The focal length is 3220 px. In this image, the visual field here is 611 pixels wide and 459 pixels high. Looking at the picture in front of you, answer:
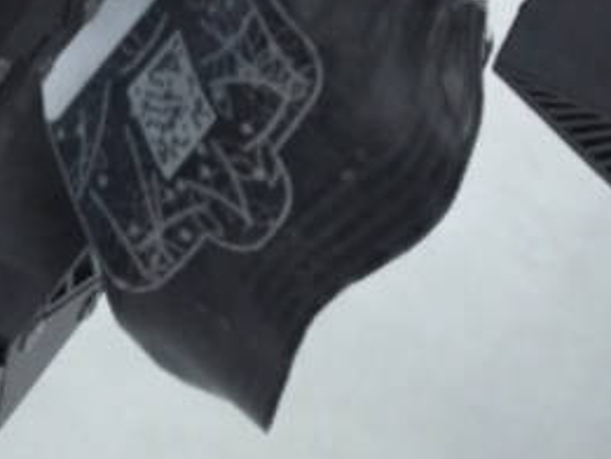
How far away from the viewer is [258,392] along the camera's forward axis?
434mm

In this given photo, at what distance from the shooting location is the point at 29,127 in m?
0.46

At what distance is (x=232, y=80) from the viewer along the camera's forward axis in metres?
0.41

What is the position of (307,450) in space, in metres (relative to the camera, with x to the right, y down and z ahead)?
(0.000, 0.045, 0.655)

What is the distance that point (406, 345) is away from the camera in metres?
0.67

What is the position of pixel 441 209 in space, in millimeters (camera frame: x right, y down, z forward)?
(17, -2, 405)

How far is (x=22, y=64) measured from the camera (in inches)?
14.96

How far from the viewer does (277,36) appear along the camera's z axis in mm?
403

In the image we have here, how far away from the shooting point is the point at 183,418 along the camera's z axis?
25.79 inches

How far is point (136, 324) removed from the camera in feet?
1.44

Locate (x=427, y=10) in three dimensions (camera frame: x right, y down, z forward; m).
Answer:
(0.015, -0.027, 0.401)

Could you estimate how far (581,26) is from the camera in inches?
19.91
